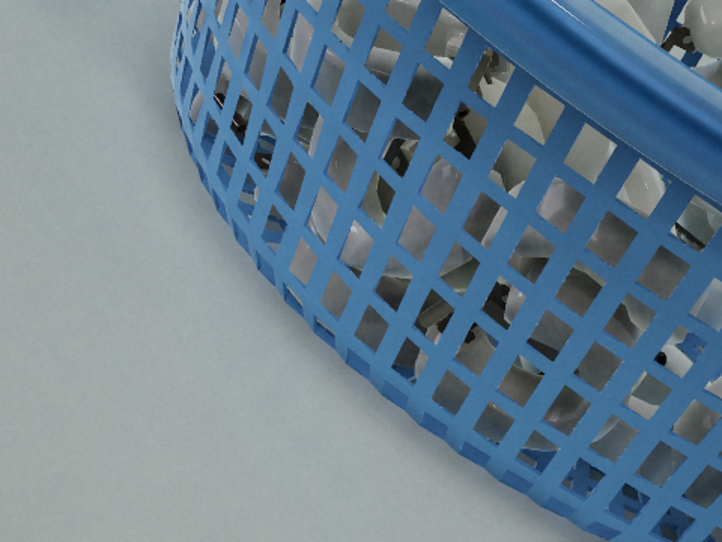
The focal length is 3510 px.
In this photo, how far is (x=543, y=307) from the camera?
0.620 meters

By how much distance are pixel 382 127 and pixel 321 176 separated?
21 mm

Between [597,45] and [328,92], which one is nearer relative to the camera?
[597,45]

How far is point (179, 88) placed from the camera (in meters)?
0.693

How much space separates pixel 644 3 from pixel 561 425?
0.499 feet

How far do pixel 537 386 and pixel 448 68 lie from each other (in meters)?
0.060

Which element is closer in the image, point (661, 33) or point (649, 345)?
point (649, 345)

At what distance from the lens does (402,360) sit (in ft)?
2.165

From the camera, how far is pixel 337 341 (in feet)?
2.140

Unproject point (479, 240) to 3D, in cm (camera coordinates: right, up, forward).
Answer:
(2.2, 0.6, 64.3)

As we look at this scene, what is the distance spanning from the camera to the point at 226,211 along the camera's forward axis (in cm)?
67.1

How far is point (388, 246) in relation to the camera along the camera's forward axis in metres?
0.634

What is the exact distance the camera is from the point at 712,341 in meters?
0.611

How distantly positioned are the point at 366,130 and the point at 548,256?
4.3 cm

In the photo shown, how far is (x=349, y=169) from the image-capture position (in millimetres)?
658

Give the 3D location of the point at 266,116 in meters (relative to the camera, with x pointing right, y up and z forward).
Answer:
(-0.017, 0.029, 0.652)

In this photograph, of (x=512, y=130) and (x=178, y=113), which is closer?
(x=512, y=130)

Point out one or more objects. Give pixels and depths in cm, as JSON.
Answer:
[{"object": "blue plastic basket", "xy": [710, 164], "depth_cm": 57.3}]
